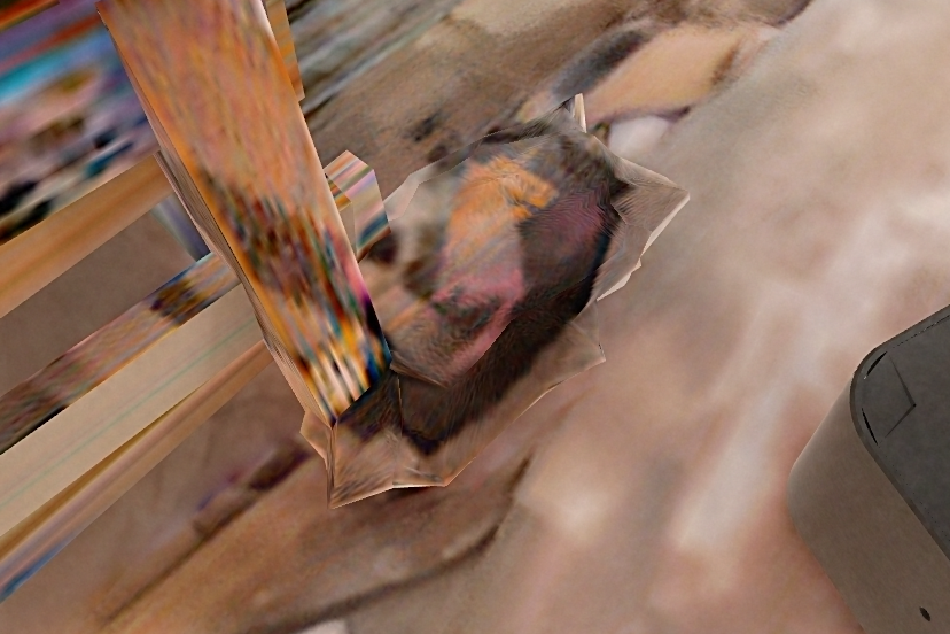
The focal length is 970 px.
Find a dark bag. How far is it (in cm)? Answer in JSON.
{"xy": [475, 339], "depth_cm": 67.7}
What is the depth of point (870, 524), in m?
0.602
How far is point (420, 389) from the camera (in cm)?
65.9
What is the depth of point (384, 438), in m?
0.655
